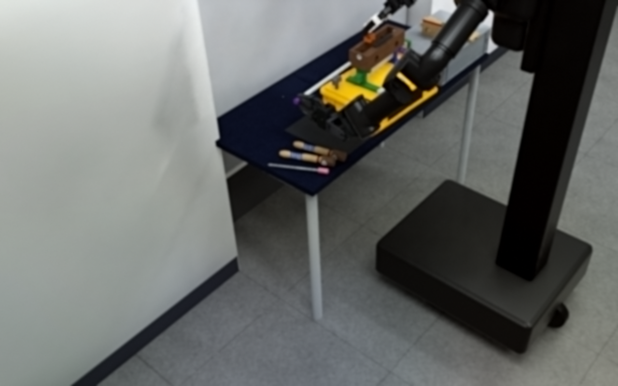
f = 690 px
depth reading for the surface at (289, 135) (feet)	8.8
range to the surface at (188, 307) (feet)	9.8
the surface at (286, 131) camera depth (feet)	8.9
